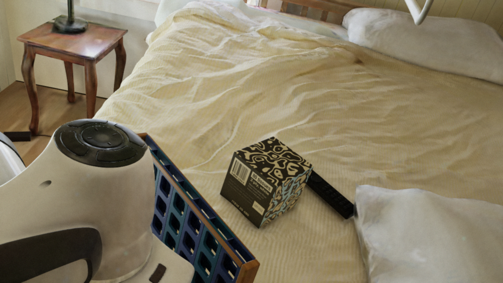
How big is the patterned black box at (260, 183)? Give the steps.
Real size ~ 16.8 cm
Endpoints: (240, 211), (288, 147)
Size in the image = sqrt((288 - 240)**2 + (211 - 147)**2) = 80 px
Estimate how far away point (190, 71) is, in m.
1.285
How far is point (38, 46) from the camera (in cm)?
191.4
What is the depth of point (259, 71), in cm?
129.0
